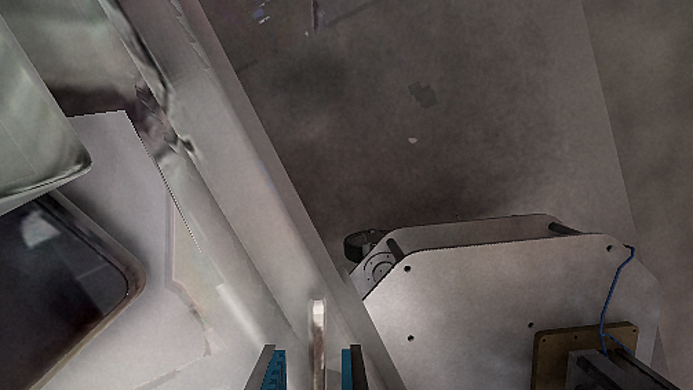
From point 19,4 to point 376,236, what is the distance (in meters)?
0.76

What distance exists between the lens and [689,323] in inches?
42.54

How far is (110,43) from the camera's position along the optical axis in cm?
9.4

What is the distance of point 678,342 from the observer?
1.09m

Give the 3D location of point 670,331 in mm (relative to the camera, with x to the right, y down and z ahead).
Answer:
(1127, 481, 1081)

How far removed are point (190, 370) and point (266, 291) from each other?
0.04 meters

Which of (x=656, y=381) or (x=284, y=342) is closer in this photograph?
(x=284, y=342)

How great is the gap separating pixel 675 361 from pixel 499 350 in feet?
3.54

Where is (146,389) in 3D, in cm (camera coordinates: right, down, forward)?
(-7.8, 7.5, 11.4)

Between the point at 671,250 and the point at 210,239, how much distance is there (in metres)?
1.45

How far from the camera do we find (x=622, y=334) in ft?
1.89

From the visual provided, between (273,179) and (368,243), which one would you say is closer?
(273,179)

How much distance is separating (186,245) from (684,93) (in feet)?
4.44

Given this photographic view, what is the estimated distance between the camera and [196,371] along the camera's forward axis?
11.3 cm

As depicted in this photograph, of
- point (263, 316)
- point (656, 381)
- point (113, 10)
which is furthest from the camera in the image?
point (656, 381)

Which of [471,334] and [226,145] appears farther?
[471,334]

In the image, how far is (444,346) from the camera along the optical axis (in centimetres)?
57.1

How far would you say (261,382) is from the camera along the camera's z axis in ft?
0.28

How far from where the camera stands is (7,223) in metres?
0.09

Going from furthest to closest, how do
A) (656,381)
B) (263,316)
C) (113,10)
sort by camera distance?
(656,381), (263,316), (113,10)

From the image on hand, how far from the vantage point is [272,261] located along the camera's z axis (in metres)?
0.11

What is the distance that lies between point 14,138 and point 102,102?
0.092 feet

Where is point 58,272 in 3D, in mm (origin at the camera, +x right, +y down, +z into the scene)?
(-89, 24, 92)
